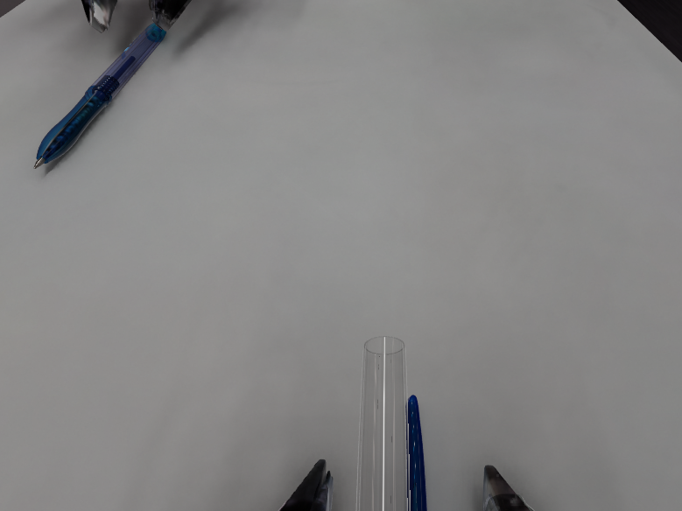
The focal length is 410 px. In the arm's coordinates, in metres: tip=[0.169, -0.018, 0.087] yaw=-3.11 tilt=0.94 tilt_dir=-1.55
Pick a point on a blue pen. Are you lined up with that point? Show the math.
Blue pen: pixel (146, 45)
Where the gripper would land if lowered straight down: (405, 494)
Offset right in the picture ≈ -0.148 m
Offset up in the picture ≈ 0.214 m
Picture right, in the arm's axes = (cos(yaw), sin(yaw)) = (cos(-3.11), sin(-3.11)) = (-1.000, -0.032)
Picture up, in the arm's axes = (-sin(yaw), cos(yaw)) = (0.032, -1.000)
Move = offset right × picture right + offset up × picture up = -0.148 × (-1.000, -0.032) + 0.214 × (0.032, -1.000) = (0.155, -0.209) m
Goal = tip + move = (0.169, -0.018) + (0.155, -0.209) = (0.324, -0.227) m
Length of the move = √(0.155² + (-0.209)²) = 0.260 m
Lined up (within 0.02 m)? 0.260 ≥ 0.02, so no
